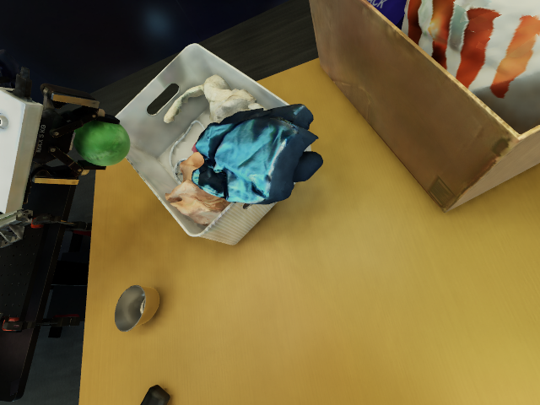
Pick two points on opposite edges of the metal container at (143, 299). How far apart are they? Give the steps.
Physical size ≈ 8.2 cm
Opposite edges: (126, 288), (143, 323)
Apparent size = √((143 - 126)² + (323 - 288)²) = 39 px
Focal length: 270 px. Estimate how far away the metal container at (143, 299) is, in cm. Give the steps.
Distance = focal length · physical size / apparent size = 270 · 8.2 / 39 = 56.8 cm
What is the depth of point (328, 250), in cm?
53.9
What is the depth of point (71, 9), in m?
1.629
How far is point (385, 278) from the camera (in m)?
0.494
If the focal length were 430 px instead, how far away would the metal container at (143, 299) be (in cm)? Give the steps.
Distance = focal length · physical size / apparent size = 430 · 8.2 / 39 = 90.4 cm
